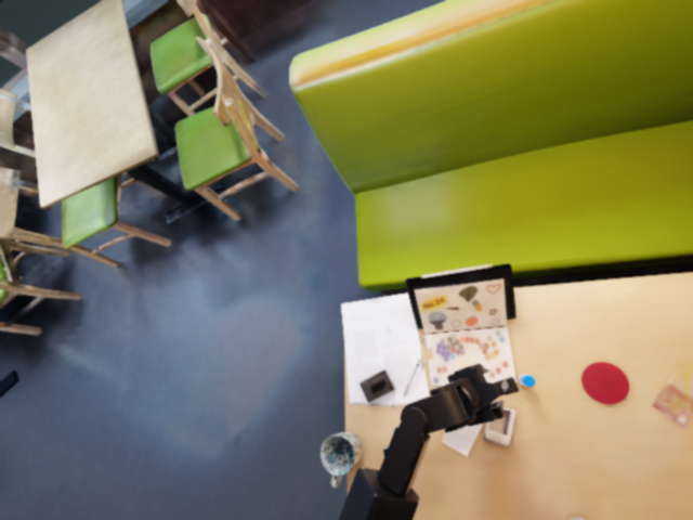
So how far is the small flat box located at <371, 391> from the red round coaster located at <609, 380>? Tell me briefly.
The distance is about 54.2 cm.
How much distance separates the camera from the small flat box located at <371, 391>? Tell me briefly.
Approximately 93.9 cm.
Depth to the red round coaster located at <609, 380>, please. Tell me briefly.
Its depth is about 80.3 cm.
